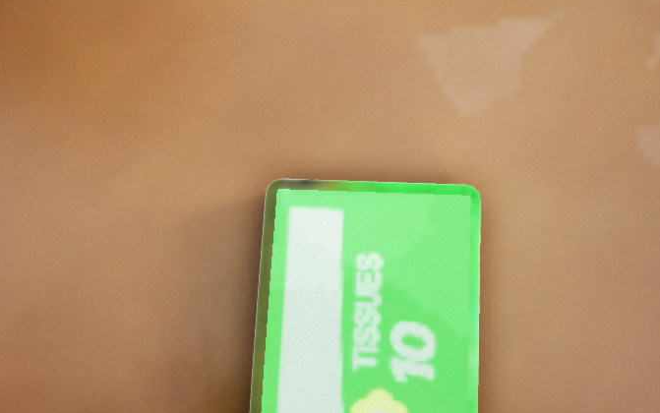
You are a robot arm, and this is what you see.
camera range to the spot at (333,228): 0.128 meters
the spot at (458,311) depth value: 0.125 meters
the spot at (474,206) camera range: 0.129 meters
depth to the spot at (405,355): 0.124 meters
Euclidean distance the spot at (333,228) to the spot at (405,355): 0.031 meters
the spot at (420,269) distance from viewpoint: 0.127 meters
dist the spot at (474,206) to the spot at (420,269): 0.018 meters
